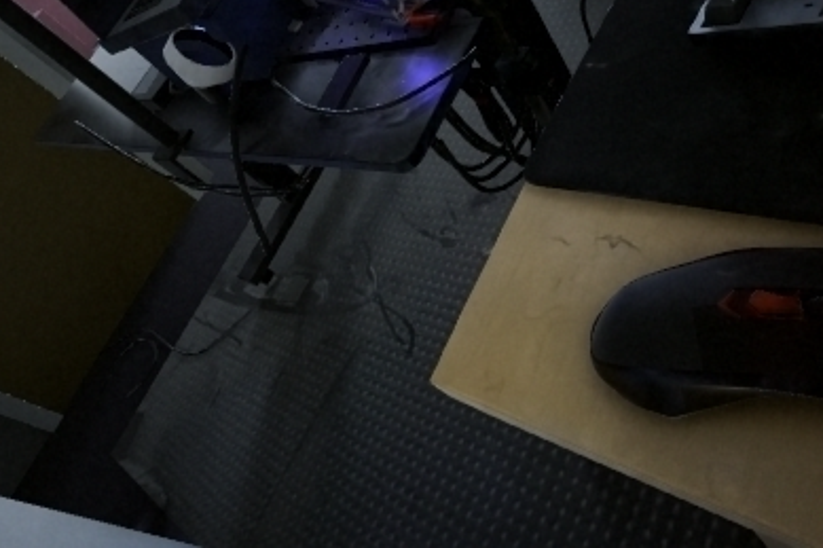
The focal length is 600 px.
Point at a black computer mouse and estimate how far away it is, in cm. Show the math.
Location: (726, 307)
Edges: (738, 249), (744, 399)
Apparent size = sqrt((744 - 738)**2 + (399 - 249)**2) = 150 px
Real size ~ 6.2 cm
Distance from the camera = focal length * real size / apparent size = 600 * 6.2 / 150 = 24.8 cm
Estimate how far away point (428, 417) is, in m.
1.243
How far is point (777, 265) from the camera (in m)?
0.249
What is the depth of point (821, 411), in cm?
23.9
